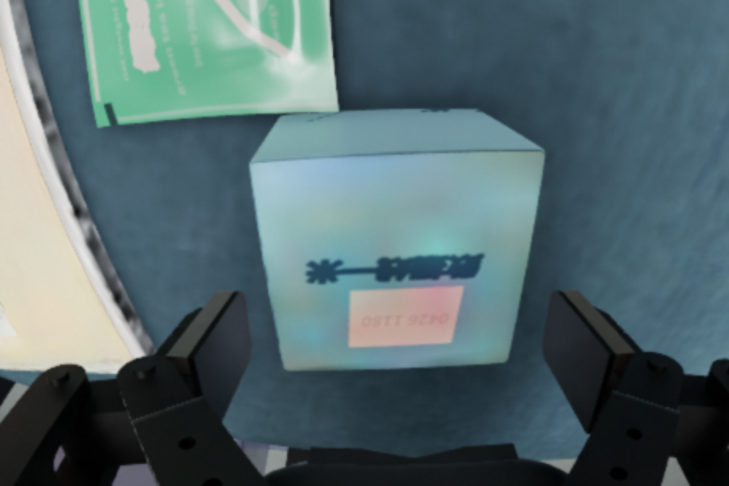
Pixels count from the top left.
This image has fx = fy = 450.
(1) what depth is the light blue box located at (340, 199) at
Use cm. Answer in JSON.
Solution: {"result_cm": 11.0}
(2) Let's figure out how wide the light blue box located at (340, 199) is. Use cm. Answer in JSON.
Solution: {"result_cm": 7.3}
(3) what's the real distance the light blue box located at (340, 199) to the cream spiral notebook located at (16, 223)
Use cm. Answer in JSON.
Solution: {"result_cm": 17.7}
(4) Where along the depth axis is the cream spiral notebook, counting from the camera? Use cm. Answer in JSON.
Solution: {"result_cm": 16.7}
